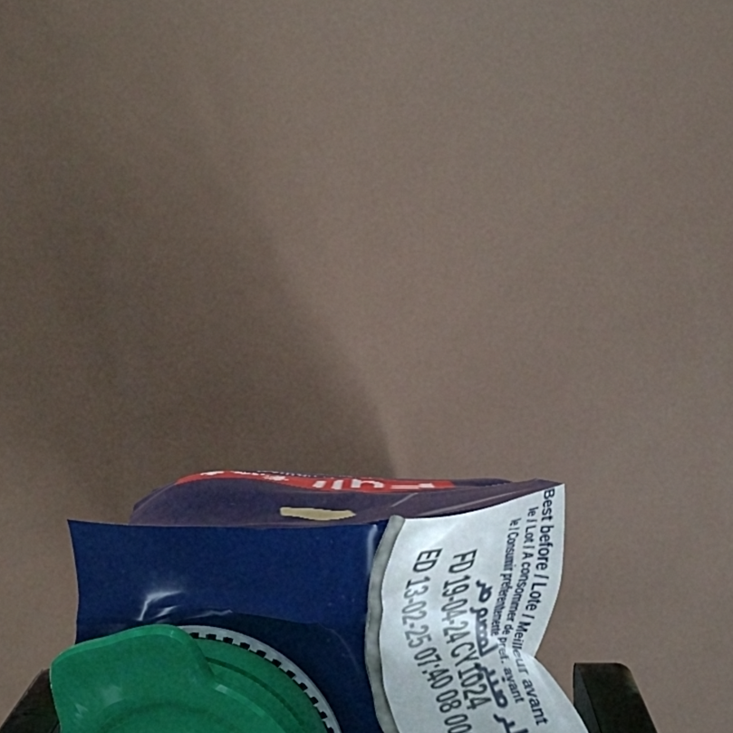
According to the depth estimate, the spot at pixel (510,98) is 39.7 cm from the camera.
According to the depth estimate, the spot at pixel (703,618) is 38.2 cm from the camera.
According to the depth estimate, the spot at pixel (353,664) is 12.8 cm from the camera.
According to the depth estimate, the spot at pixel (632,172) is 39.4 cm from the camera.
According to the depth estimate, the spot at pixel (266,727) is 12.2 cm from the camera.
